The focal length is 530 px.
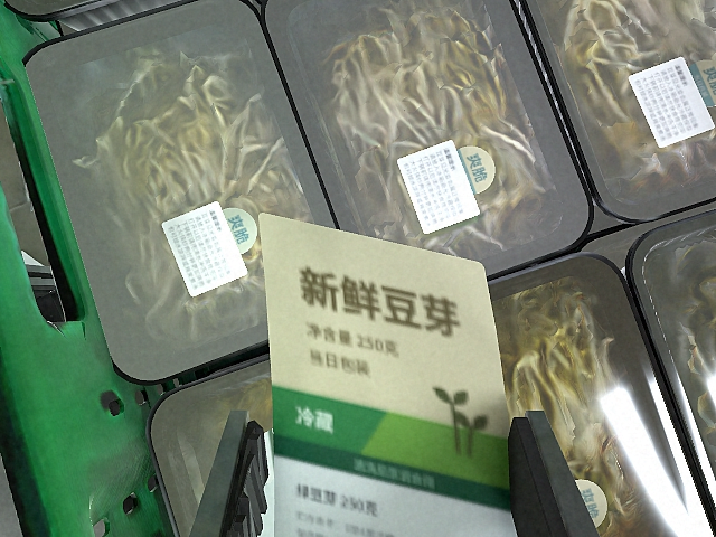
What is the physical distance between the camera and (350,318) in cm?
12.2

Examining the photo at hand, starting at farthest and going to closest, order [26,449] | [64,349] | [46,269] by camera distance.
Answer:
[46,269] → [64,349] → [26,449]

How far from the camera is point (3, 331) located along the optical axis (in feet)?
0.60

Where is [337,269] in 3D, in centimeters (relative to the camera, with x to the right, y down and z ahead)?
(-0.5, 0.0, 12.3)

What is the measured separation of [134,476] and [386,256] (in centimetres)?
19.8

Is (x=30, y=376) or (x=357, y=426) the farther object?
(x=30, y=376)

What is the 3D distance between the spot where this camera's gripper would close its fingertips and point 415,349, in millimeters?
22

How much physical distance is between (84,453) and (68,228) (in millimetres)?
109

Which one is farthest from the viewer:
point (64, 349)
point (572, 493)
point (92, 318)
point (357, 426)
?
point (92, 318)

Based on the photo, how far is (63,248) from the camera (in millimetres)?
250

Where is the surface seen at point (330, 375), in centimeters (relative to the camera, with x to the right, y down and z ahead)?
(-0.6, 2.4, 12.0)

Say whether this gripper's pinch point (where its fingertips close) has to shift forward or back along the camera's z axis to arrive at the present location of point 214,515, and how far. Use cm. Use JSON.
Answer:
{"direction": "back", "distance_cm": 2.5}

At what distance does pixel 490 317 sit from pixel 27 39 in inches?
11.53

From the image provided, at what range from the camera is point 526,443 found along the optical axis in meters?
0.11

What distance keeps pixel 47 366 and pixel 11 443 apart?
32 millimetres

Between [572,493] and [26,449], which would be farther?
[26,449]

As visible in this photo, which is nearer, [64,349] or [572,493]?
[572,493]

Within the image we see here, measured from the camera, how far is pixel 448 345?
0.12 meters

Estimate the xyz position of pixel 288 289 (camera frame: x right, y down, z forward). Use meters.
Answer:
(-0.016, 0.005, 0.122)

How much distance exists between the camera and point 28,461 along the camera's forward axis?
177 millimetres

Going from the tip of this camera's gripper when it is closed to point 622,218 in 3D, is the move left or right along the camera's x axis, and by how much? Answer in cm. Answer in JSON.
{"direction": "right", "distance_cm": 12.5}

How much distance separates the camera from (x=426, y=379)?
12.0 centimetres

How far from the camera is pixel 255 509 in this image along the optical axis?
0.11 m

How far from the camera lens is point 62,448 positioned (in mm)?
194

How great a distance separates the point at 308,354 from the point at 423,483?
0.126 feet

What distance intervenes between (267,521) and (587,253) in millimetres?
207

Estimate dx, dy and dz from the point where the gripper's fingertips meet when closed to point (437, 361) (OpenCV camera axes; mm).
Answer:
(12, -18, 1)
